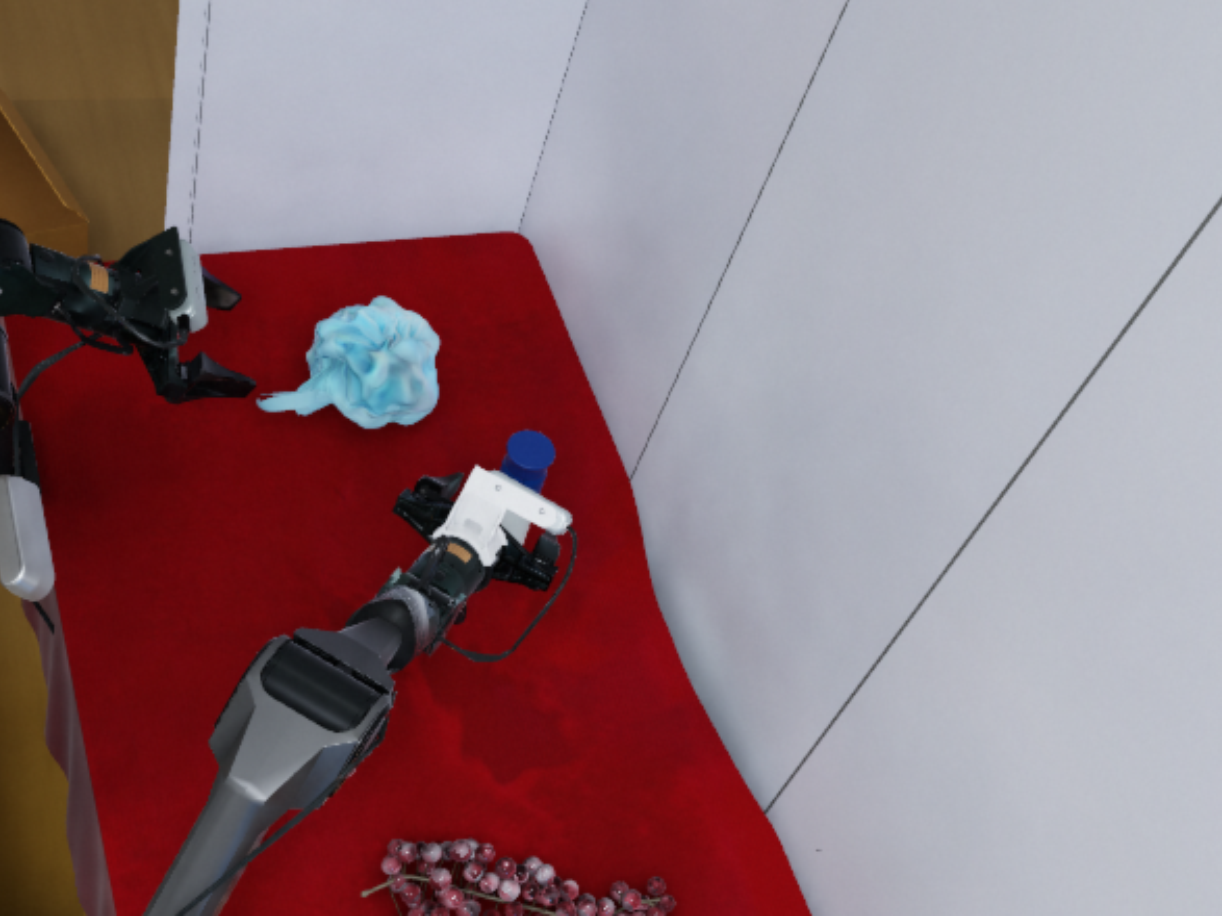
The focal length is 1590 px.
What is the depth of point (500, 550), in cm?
148.9
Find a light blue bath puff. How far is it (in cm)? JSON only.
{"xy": [373, 384], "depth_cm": 164.6}
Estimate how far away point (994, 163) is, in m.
1.164
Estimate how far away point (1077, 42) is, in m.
1.070
